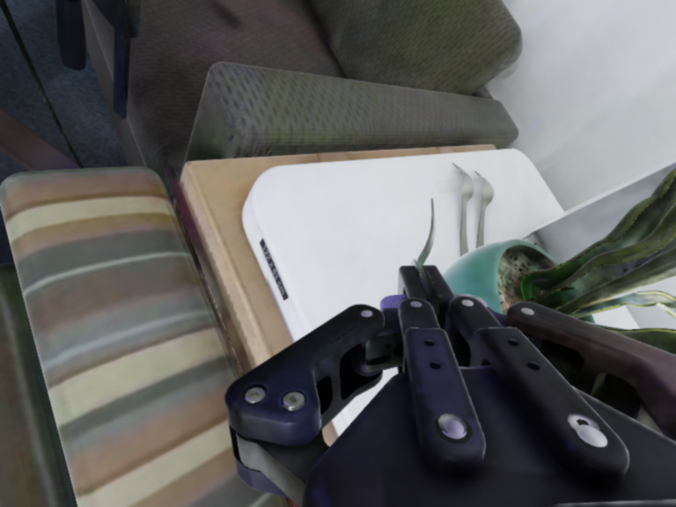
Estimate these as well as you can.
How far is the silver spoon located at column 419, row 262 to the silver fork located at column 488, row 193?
I get 336 mm.
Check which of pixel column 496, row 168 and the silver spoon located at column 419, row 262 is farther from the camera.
I think pixel column 496, row 168.
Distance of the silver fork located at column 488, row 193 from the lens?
Depth: 474 mm.
